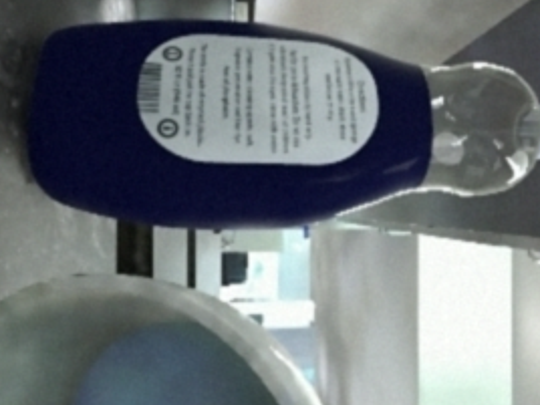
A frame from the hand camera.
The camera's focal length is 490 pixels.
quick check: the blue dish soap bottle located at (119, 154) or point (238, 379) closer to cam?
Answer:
point (238, 379)
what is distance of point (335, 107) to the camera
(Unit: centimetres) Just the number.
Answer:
22.3
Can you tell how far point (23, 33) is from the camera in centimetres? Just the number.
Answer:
21.8
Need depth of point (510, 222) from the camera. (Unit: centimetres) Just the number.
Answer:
65.0
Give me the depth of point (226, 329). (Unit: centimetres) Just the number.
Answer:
11.1
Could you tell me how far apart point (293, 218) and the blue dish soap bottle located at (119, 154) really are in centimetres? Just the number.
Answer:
7.8
